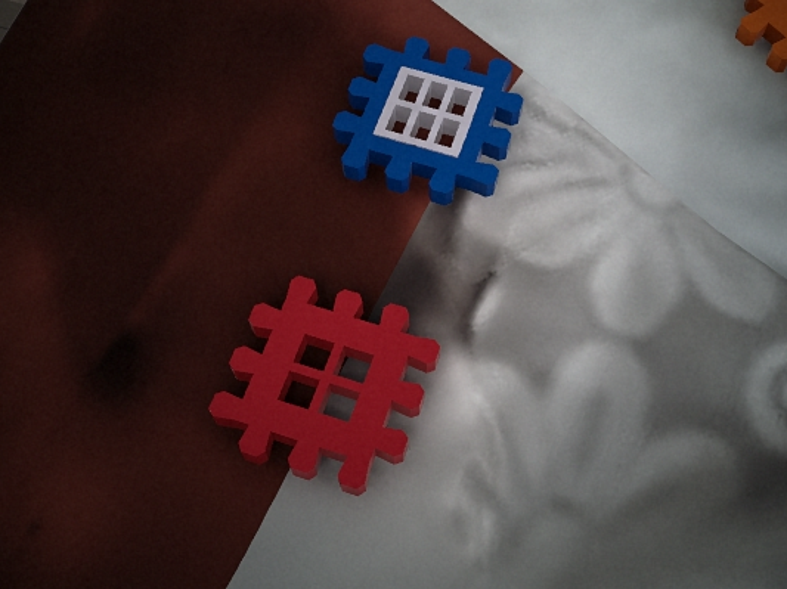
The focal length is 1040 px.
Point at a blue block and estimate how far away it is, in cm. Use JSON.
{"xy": [480, 114], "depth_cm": 28.9}
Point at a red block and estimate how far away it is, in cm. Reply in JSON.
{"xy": [344, 446], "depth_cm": 24.6}
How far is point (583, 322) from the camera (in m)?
0.27
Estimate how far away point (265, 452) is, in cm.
24.6
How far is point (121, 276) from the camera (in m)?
0.27
